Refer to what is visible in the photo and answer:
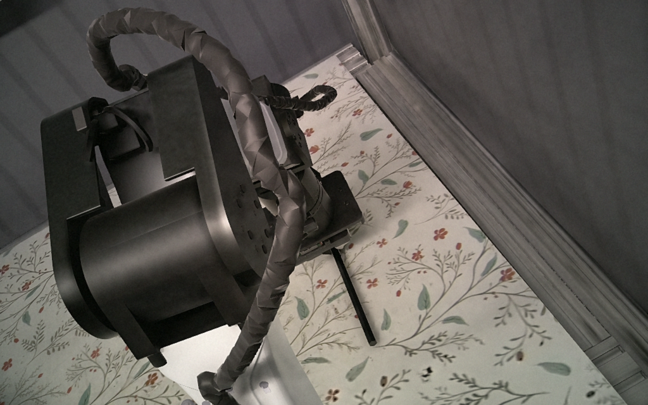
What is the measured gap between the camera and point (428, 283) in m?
0.723

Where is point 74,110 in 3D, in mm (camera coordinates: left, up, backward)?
(125, 46, -341)

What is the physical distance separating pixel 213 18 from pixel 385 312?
0.538m

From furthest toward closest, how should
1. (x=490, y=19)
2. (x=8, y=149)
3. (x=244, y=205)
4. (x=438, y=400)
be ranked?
(x=8, y=149) → (x=438, y=400) → (x=490, y=19) → (x=244, y=205)

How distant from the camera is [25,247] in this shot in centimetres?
105.8

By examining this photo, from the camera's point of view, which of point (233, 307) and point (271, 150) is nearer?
point (271, 150)

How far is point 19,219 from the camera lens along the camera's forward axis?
1.091m

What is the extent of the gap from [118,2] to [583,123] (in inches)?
27.08

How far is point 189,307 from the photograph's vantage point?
33.4 cm

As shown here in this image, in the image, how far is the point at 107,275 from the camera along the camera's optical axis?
317mm

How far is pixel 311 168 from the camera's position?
0.682m

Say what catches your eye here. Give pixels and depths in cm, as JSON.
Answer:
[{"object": "black hex key", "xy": [354, 299], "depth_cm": 73.3}]

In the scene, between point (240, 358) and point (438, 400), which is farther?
point (438, 400)

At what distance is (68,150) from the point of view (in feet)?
1.129

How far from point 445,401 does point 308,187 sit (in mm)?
236

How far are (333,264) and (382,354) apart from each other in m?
0.140

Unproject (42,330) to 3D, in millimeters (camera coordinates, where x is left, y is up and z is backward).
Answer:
(380, -172, -915)

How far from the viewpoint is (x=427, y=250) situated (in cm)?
75.1
